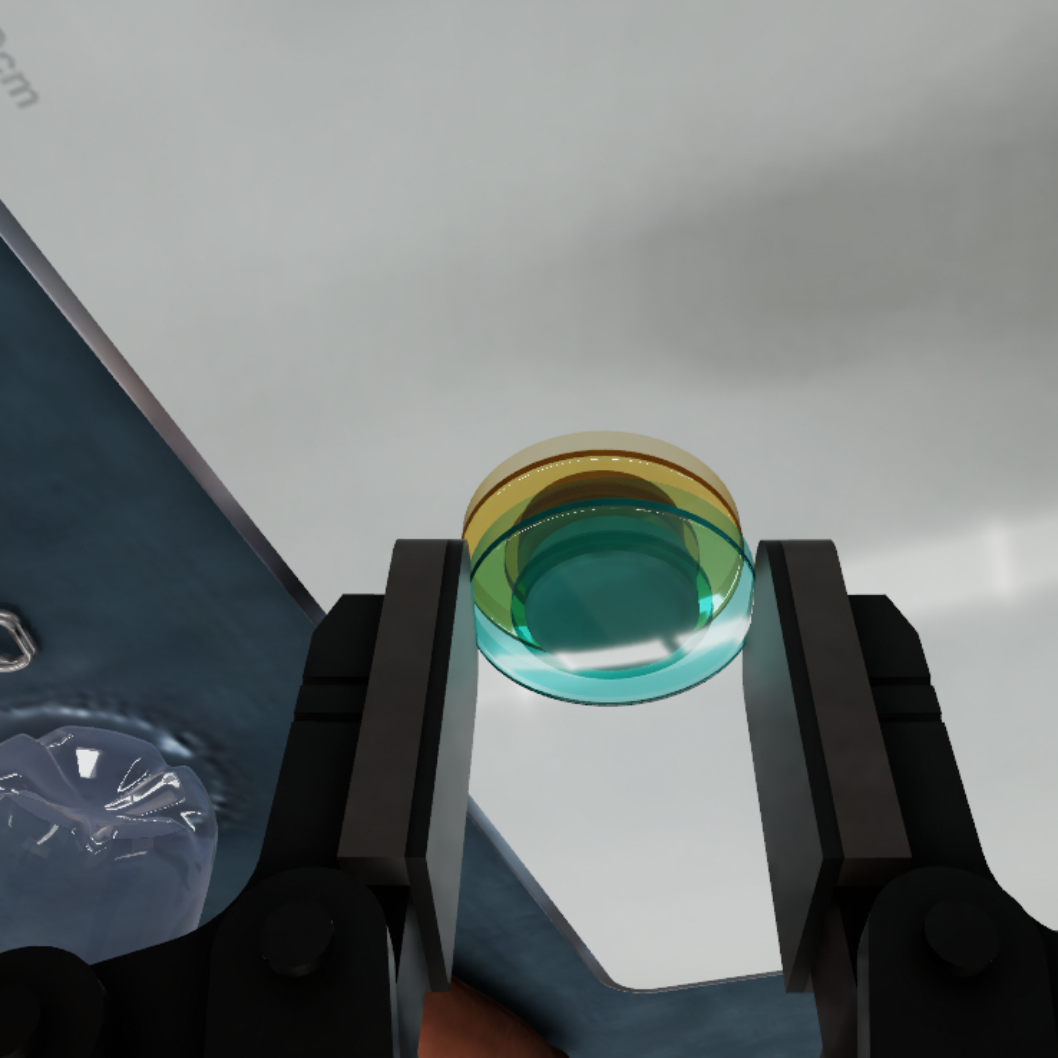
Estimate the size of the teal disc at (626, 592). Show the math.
True size: about 2.9 cm
Edge pixels: (470, 592), (755, 592)
Apparent size = 755 - 470 = 285 px
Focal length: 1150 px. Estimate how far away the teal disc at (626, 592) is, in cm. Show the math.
Distance = focal length * true size / apparent size = 1150 * 2.9 / 285 = 11.7 cm
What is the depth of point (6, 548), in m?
0.200
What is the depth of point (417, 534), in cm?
18.9
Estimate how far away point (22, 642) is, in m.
0.213
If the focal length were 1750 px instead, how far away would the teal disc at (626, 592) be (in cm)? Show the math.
Distance = focal length * true size / apparent size = 1750 * 2.9 / 285 = 17.8 cm
